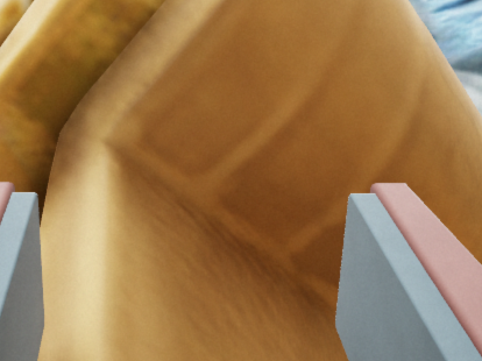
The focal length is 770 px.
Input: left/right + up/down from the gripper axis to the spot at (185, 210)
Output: Right: 1 mm / down: 12 mm
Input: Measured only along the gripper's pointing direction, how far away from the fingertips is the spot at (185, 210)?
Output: Roughly 38 mm
